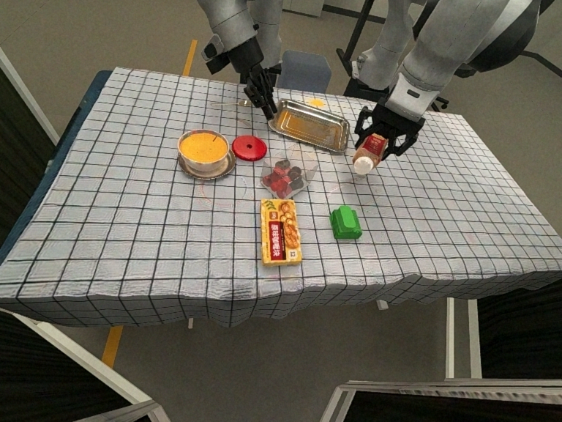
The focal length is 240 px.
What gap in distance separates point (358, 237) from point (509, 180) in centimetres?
72.3

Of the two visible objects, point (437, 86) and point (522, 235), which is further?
point (522, 235)

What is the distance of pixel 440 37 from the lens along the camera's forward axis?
362 millimetres

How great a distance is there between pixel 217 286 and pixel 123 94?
637 mm

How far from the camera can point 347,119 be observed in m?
0.88

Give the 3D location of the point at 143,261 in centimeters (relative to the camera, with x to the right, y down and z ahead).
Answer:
(-25.9, 9.5, 45.8)

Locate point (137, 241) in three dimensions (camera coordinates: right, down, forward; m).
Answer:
(-0.280, 0.059, 0.477)

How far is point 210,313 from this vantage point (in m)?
0.52

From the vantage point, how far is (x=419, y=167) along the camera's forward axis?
31.83 inches

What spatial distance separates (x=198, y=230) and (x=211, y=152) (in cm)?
19.7

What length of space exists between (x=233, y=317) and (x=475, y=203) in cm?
79.3

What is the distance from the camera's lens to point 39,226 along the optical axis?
0.46m

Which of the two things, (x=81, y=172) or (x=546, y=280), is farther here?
(x=546, y=280)

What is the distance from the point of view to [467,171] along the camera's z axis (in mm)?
849

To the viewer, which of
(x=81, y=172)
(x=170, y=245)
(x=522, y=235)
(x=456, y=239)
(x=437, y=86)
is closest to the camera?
(x=437, y=86)

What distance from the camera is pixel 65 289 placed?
16.08 inches

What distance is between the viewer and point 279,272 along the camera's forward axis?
50.3cm
